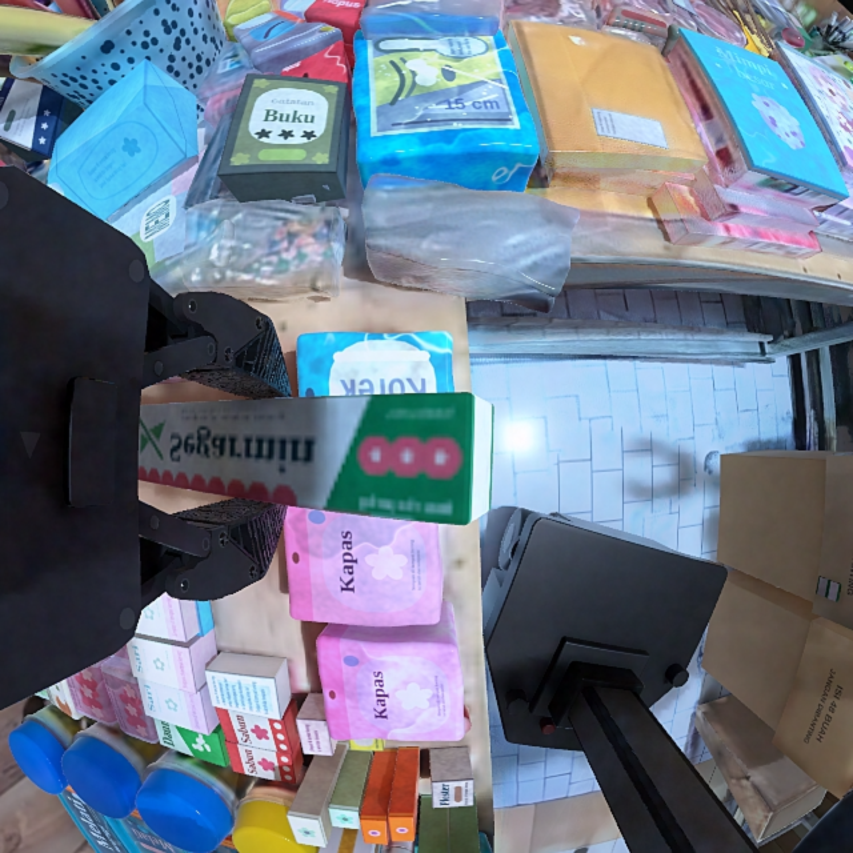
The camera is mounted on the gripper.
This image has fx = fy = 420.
pointing at the orange envelopes at (x=629, y=100): required horizontal and vertical move
a) 253 millimeters right, then 321 millimeters down
b) 253 millimeters left, then 321 millimeters down
c) 253 millimeters right, then 321 millimeters up
d) 253 millimeters left, then 321 millimeters up
c

Tell me if the dark book at (x=297, y=121) is further right than the fingers.
a) No
b) Yes
a

would 40 millimeters of forward travel leave the gripper short of the dark book at (x=297, y=121)
a) Yes
b) No
a

From the gripper's perspective, how far above or below its aim is the dark book at (x=297, y=121)?
a) 272 millimeters down
b) 272 millimeters up
b

